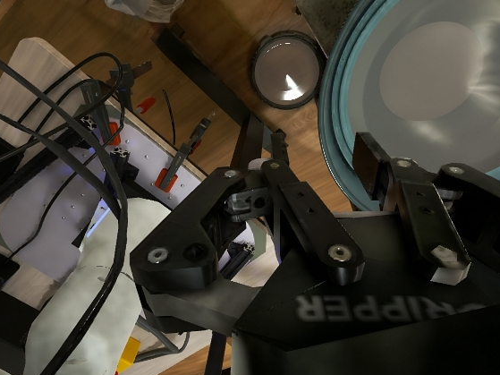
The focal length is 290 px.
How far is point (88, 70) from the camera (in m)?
1.26
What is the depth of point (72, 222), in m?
0.59
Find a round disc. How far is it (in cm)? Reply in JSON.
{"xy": [273, 72], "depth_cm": 120.4}
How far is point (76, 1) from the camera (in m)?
1.14
